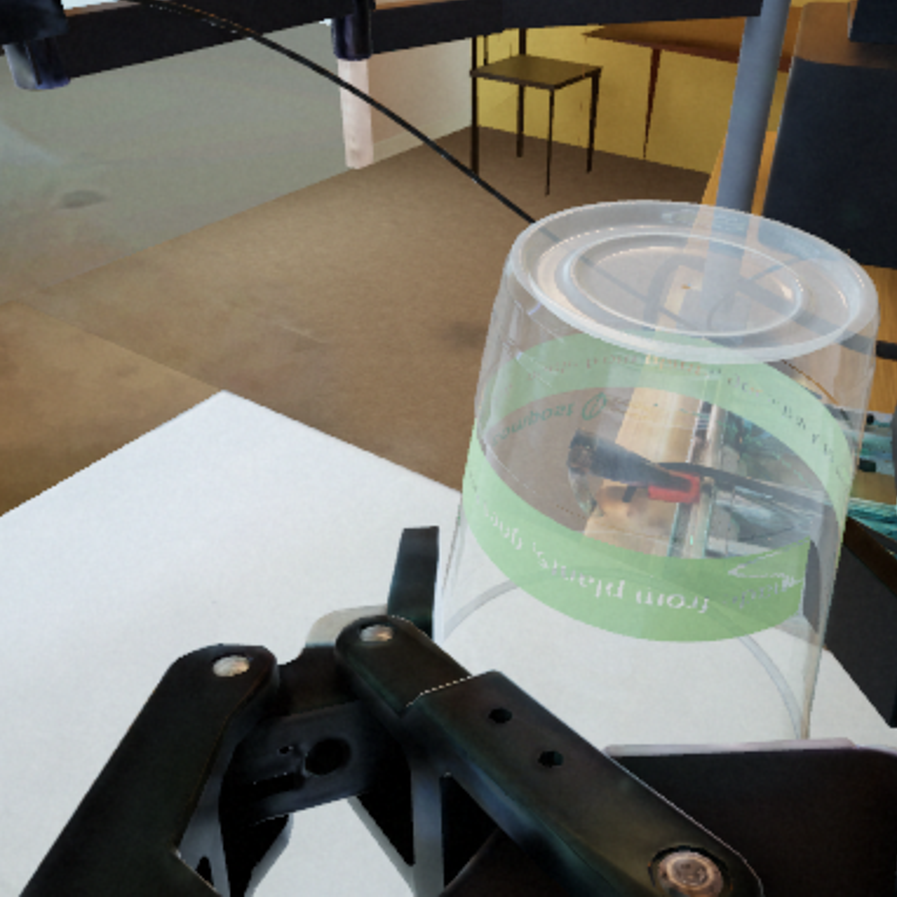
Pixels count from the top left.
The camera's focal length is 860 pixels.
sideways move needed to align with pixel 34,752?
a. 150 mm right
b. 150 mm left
b
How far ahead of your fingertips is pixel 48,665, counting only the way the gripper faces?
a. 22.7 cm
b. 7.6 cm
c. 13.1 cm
b
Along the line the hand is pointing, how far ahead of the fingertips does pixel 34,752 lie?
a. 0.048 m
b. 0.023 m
a
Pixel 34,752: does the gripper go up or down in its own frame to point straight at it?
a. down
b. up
a
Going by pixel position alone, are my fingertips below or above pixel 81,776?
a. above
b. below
a
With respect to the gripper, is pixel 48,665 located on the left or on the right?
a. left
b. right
a
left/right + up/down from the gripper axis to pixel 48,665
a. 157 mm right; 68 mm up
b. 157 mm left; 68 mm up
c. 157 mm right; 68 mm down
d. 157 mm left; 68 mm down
d
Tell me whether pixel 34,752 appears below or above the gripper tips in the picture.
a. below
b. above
a
